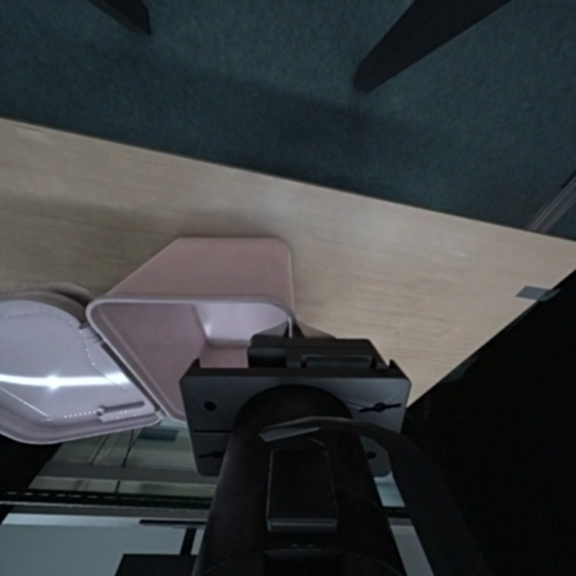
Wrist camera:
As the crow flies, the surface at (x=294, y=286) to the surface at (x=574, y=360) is 147.8cm.
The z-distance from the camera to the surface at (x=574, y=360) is 89.7cm.
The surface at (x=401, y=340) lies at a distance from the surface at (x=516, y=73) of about 87.6cm.
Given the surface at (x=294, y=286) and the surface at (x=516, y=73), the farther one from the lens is the surface at (x=516, y=73).
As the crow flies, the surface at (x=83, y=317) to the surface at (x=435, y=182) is 101.1cm.
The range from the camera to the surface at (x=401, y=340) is 35.0cm.
